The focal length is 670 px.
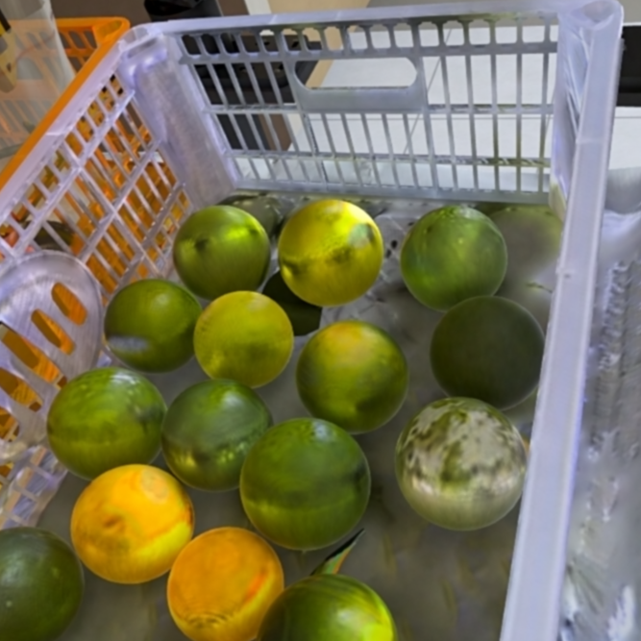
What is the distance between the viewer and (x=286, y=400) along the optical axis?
0.389 m

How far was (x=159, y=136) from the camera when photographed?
0.462 metres

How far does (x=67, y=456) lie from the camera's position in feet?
1.154

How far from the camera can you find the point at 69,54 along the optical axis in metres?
0.504

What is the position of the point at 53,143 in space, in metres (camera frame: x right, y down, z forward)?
(-0.144, -0.096, 0.378)

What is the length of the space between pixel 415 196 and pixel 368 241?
0.303 ft

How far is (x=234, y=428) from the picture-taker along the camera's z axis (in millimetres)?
333

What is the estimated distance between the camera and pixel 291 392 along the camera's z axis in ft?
1.284

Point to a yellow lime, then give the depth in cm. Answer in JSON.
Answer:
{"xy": [315, 264], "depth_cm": 37.6}

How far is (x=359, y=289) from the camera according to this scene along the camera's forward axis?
391 mm

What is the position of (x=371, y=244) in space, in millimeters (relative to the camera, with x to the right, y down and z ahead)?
(30, -43, 385)

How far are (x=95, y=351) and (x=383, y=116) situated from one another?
0.228 m

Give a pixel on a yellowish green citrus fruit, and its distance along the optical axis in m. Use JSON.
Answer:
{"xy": [345, 384], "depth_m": 0.322}

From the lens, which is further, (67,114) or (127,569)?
(67,114)

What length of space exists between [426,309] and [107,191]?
0.224m

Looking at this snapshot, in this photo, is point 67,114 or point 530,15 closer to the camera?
point 530,15

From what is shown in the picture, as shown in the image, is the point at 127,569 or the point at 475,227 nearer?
the point at 127,569

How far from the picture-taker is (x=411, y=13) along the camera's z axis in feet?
1.178

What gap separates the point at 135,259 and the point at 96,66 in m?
0.118
